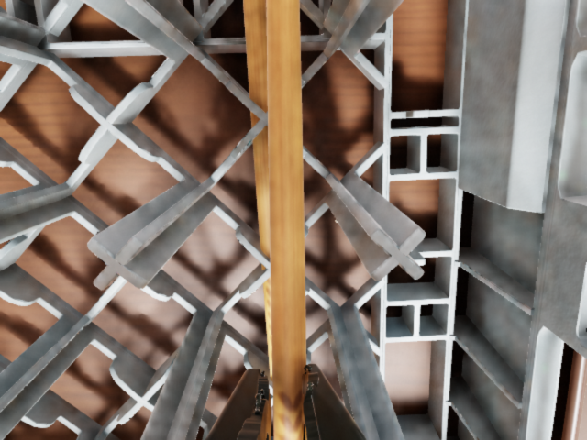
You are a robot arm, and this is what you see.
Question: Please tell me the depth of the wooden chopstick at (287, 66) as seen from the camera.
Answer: Around 8.7 cm

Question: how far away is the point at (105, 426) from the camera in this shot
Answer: Around 17.4 cm

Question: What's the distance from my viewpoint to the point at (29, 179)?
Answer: Around 14.8 cm

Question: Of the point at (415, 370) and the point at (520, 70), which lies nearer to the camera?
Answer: The point at (520, 70)

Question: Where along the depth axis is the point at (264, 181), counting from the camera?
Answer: Around 14.2 cm

